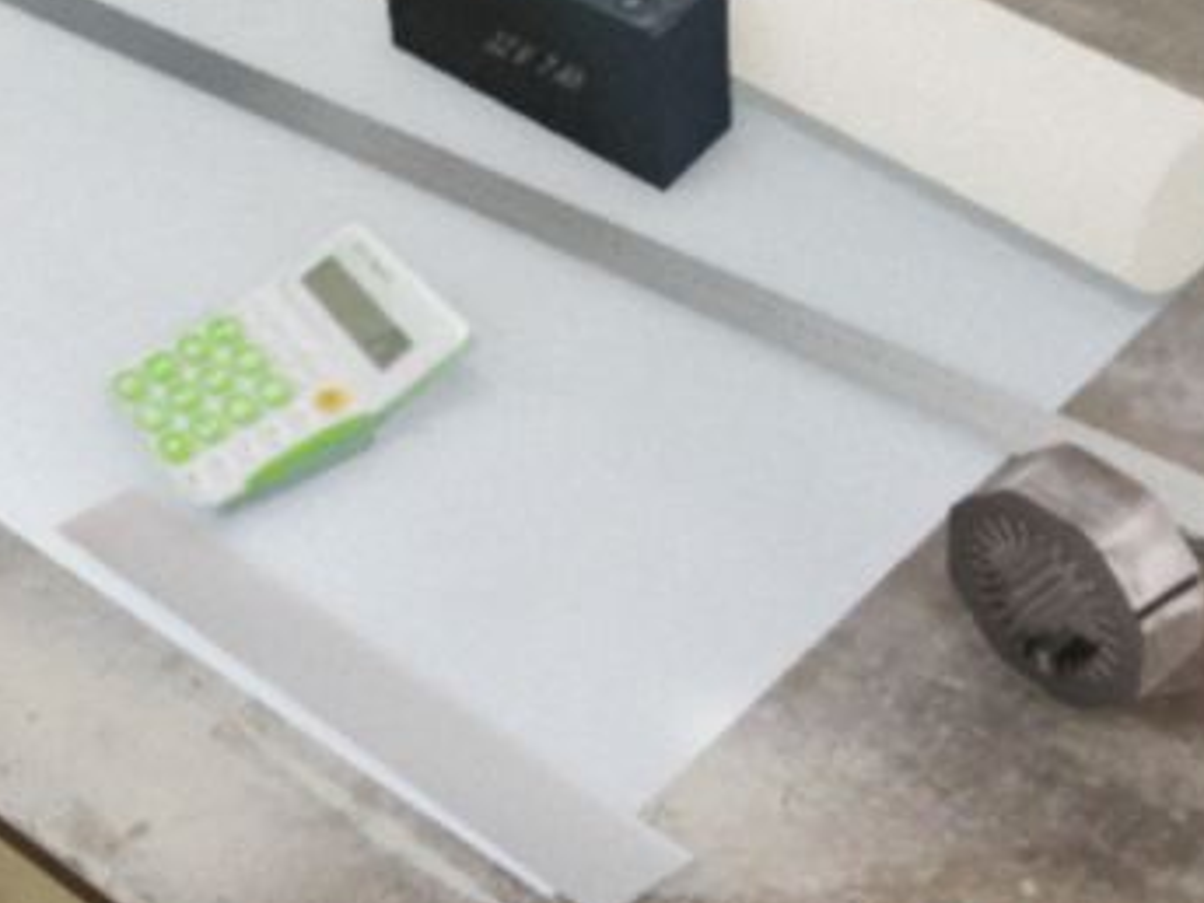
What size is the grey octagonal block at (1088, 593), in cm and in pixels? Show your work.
Real size ≈ 10.1 cm
Edge pixels: (1003, 465), (1151, 688)
Size in pixels = √((1151 - 1003)² + (688 - 465)²) = 268 px
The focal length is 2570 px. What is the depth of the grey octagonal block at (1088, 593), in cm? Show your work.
Distance = focal length · real size / size in pixels = 2570 · 10.1 / 268 = 96.9 cm
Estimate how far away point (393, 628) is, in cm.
108.8
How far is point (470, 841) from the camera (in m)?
0.996
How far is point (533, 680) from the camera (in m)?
1.058
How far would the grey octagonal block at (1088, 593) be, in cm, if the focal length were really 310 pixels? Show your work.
Distance = focal length · real size / size in pixels = 310 · 10.1 / 268 = 11.7 cm
